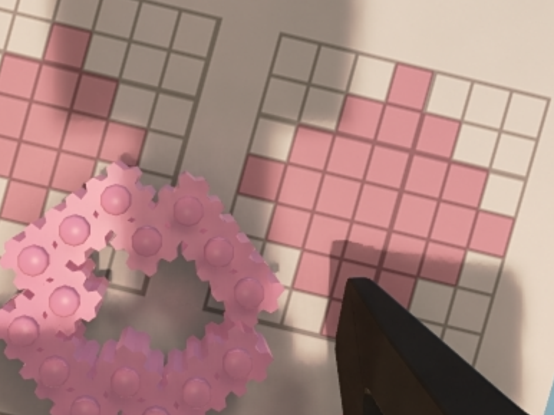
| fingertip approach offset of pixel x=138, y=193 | 11 mm. |
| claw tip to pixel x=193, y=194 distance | 20 mm. |
